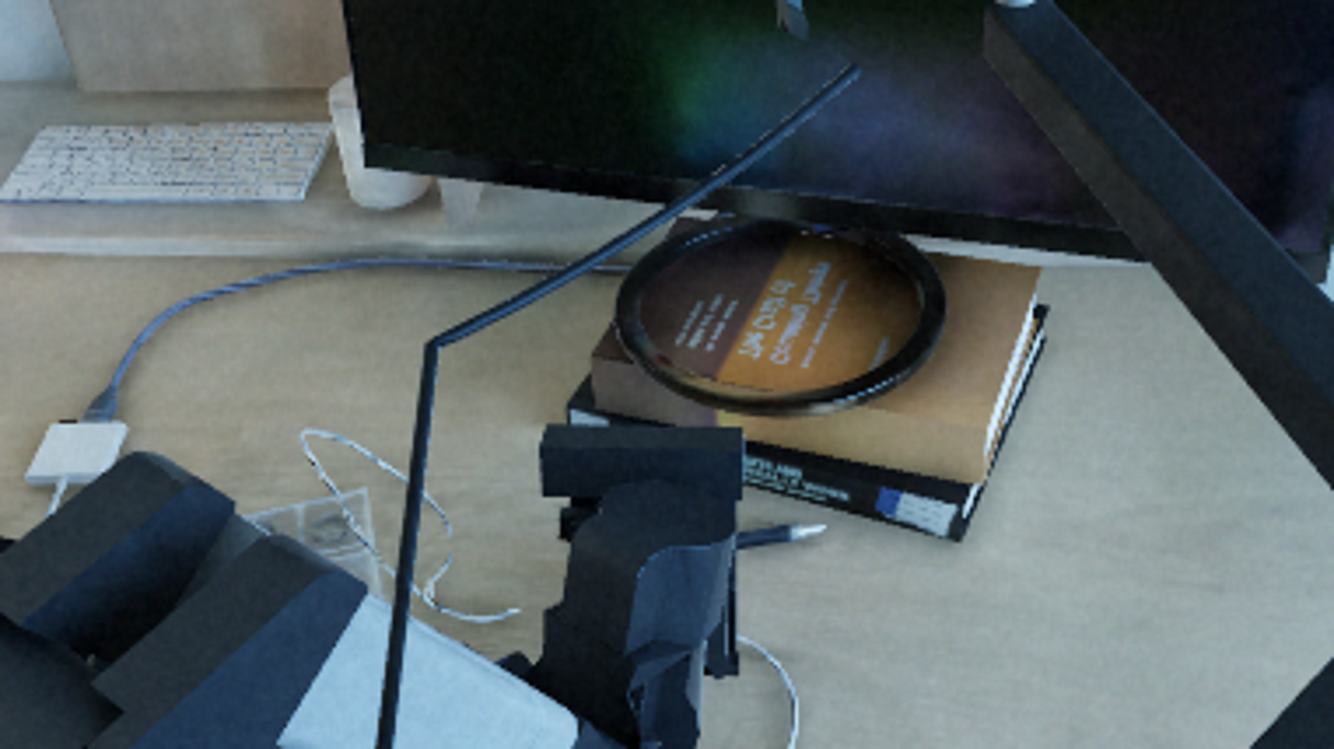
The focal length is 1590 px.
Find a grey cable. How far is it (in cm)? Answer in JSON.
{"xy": [103, 407], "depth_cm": 111.6}
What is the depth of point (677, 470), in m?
0.708
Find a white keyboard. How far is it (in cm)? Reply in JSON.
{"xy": [260, 155], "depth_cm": 132.5}
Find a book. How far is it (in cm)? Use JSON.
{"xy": [898, 505], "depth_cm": 92.0}
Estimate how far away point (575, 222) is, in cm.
120.1
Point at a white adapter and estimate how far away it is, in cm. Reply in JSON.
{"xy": [57, 456], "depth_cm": 108.2}
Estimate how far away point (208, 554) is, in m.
0.490
